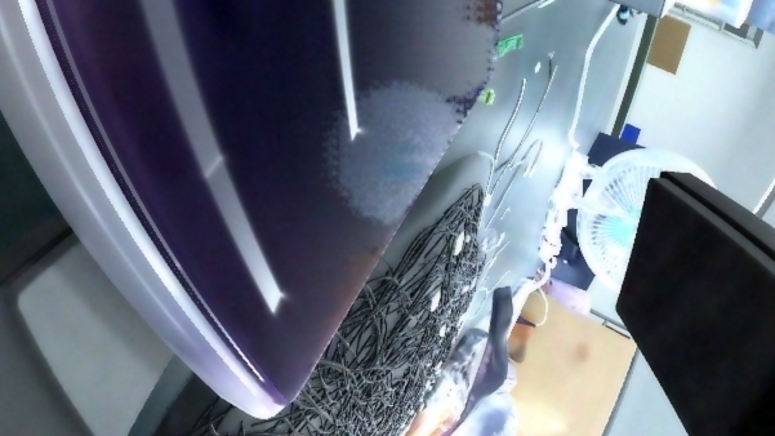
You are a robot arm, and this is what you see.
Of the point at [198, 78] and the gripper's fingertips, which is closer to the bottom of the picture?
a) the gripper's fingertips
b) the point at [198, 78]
a) the gripper's fingertips
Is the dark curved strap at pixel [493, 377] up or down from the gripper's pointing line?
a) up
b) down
b) down
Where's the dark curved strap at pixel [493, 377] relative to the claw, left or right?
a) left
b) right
b) right
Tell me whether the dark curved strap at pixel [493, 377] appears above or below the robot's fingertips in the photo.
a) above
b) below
b) below
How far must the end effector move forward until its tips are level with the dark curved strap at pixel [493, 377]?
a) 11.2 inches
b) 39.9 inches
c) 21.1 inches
a) 11.2 inches
